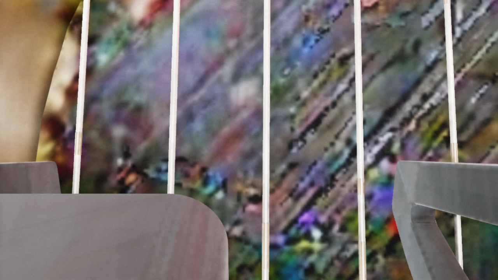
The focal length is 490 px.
(1) How far ahead of your fingertips is the spot at pixel 386,250, counting only the way the gripper faces? In metres, please. Tell me briefly.
Solution: Roughly 0.037 metres.
(2) Is the gripper lined up with the spot at pixel 386,250 to within 0.04 metres? Yes or no?
Solution: no
(3) How far is the spot at pixel 496,1 in front of your fingers, counting only the direction they point? In metres, please. Tell me briefly.
Solution: The spot at pixel 496,1 is 0.083 metres ahead.
(4) Calculate the tool-frame translation, excluding approach, that aligns the gripper with the spot at pixel 496,1. In metres, please. Tell me briefly.
Solution: 0.105 metres right and 0.041 metres up.
(5) In this image, how far are the gripper's fingertips from the spot at pixel 29,152? In metres, please. Tell me briefly.
Solution: 0.104 metres, roughly.
